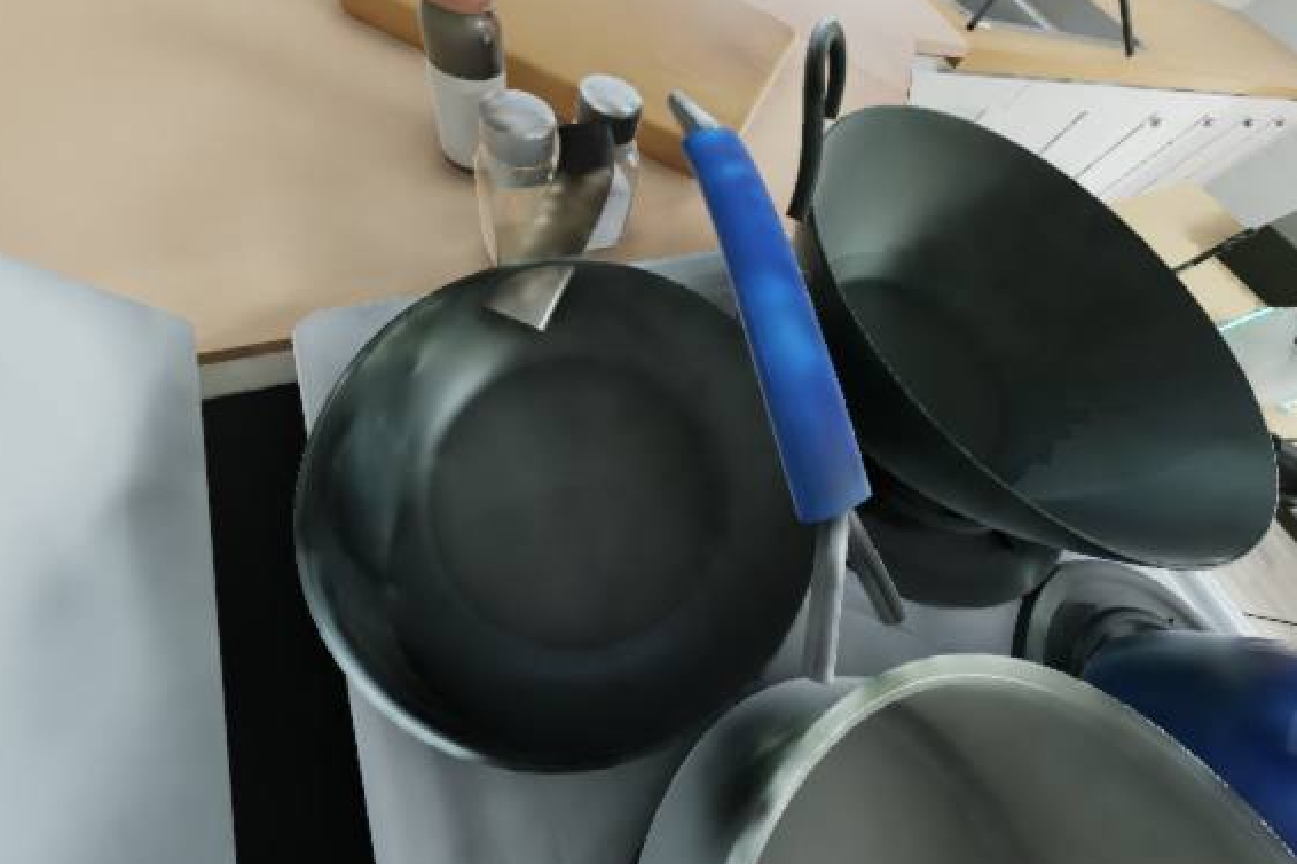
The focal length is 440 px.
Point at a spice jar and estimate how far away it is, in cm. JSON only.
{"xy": [470, 26], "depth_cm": 21.5}
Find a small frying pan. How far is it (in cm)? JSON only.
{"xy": [555, 429], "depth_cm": 18.8}
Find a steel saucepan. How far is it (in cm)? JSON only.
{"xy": [995, 739], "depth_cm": 14.5}
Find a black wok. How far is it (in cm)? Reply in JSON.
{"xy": [1039, 333], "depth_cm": 28.5}
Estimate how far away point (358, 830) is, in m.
0.150
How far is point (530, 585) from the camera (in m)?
0.160
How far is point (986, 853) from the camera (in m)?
0.157
